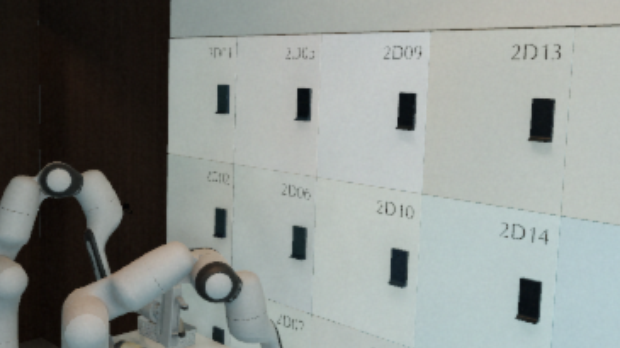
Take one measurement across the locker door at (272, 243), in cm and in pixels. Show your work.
Real size ≈ 43.7 cm
Endpoints: (271, 300), (275, 170)
Size in pixels = √((275 - 271)² + (300 - 170)²) = 130 px
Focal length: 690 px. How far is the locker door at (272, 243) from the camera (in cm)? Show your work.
Depth = focal length · real size / size in pixels = 690 · 43.7 / 130 = 231.9 cm
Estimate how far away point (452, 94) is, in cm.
179.9
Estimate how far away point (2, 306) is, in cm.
200.4
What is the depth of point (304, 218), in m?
2.182
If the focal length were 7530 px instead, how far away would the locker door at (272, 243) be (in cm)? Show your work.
Depth = focal length · real size / size in pixels = 7530 · 43.7 / 130 = 2531.2 cm
